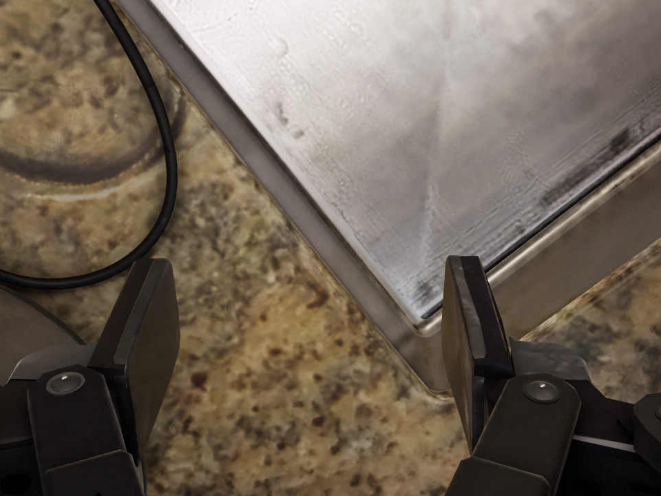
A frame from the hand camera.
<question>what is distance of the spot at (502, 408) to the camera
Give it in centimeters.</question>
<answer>Approx. 12.9 cm.</answer>
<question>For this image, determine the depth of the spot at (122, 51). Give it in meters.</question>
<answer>Approx. 0.472 m.</answer>
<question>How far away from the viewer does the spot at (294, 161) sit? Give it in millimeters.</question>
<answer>Approx. 630 mm.</answer>
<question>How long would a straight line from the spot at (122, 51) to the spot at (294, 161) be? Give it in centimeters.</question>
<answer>Approx. 18.5 cm.</answer>
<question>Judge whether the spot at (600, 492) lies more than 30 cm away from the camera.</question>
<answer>No.</answer>
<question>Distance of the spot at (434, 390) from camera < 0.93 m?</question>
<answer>Yes.</answer>
